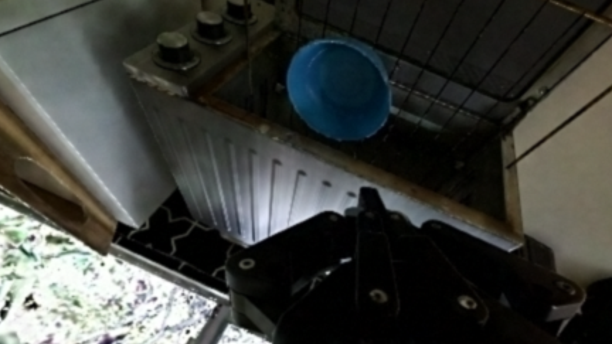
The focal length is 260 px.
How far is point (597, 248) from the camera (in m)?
0.525
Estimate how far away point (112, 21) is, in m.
0.295
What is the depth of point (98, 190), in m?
0.406
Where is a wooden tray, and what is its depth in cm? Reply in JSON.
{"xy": [2, 139], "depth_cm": 27.7}
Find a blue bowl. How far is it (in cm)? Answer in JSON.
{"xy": [336, 71], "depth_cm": 28.8}
